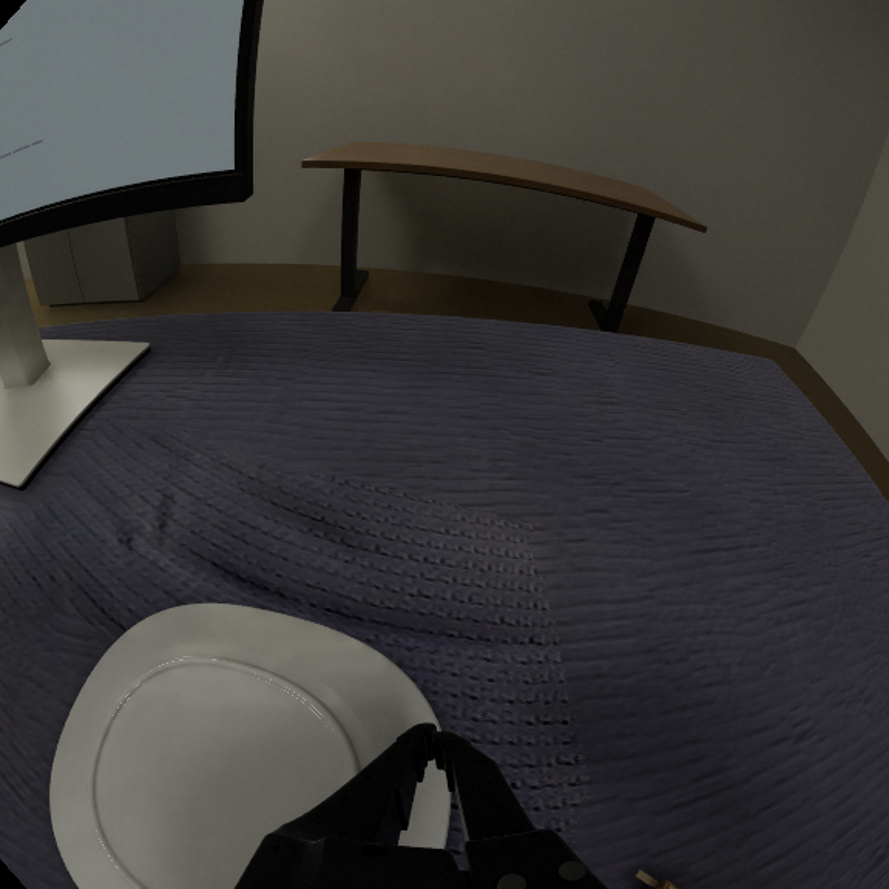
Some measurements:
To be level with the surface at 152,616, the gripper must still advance 2.0 inches.
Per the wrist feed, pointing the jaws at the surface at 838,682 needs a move down.
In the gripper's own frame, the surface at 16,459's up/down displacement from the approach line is 3.1 inches up.
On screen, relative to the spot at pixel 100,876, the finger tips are higher.
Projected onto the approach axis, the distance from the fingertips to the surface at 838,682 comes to 3.4 inches.
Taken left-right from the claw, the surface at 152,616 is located 7.0 inches left.
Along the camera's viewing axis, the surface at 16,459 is 8.0 inches out.
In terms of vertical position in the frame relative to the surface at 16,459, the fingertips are further down.
